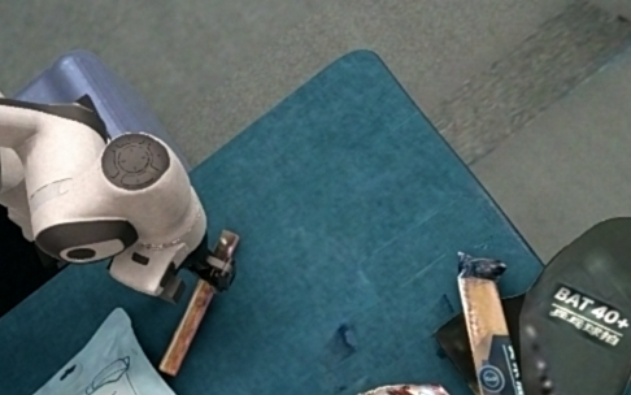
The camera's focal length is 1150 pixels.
the dark racket case near x=612, y=267 z-depth: 135 centimetres
Distance (the brown wooden rod near x=172, y=365, the surface at x=396, y=248): 33 centimetres
depth reading for the brown wooden rod near x=172, y=365: 149 centimetres
3D dist the dark racket case near x=612, y=267 to the surface at x=530, y=328: 12 centimetres
the surface at x=307, y=231 depth (from camera): 151 centimetres
